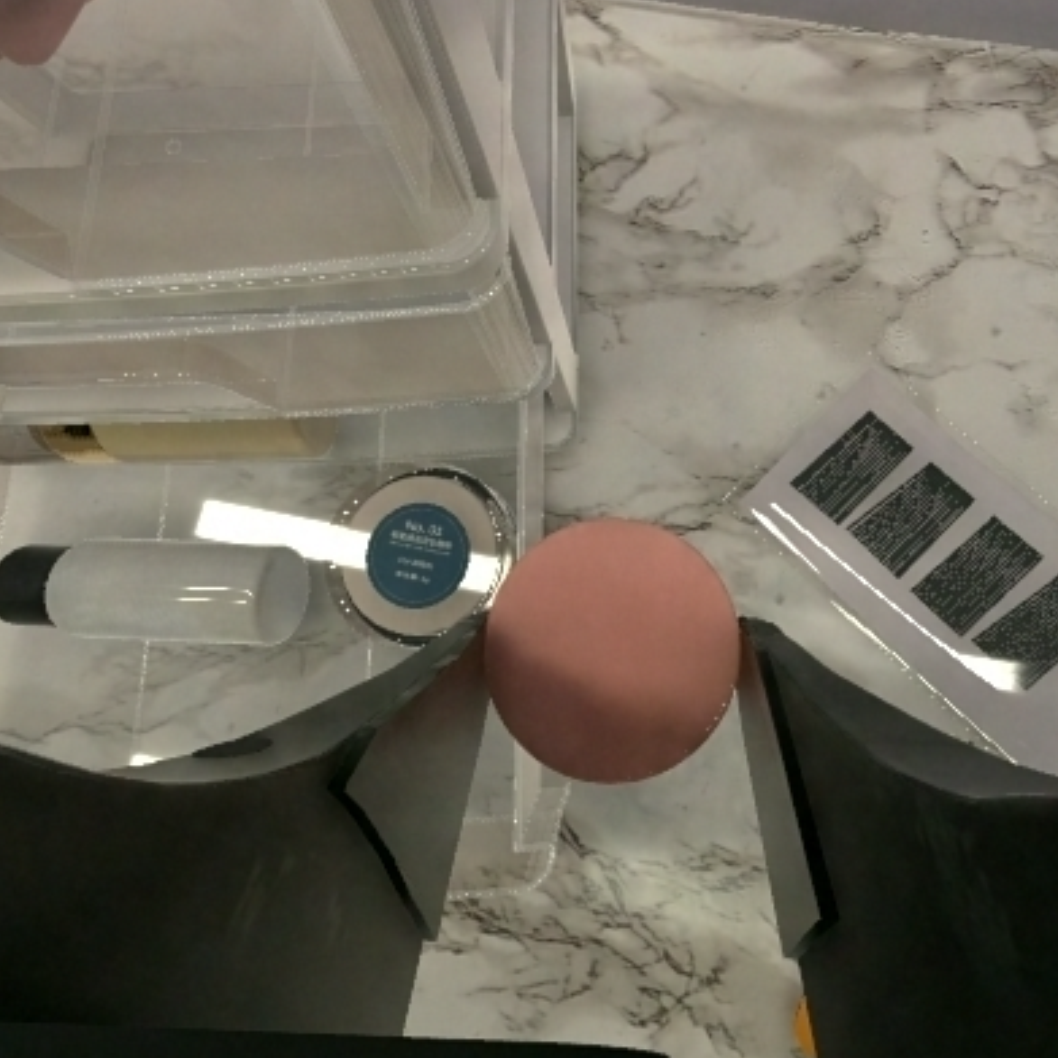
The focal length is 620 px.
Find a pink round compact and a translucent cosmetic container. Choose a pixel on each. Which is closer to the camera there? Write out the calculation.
Pink round compact: at (604, 658), depth ~ 13.4 cm
Translucent cosmetic container: at (93, 572), depth ~ 20.1 cm
Compare the depths: 13.4 < 20.1
Closer to the camera: pink round compact
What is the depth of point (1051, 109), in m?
0.269
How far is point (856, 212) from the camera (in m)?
0.263
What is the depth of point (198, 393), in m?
0.179
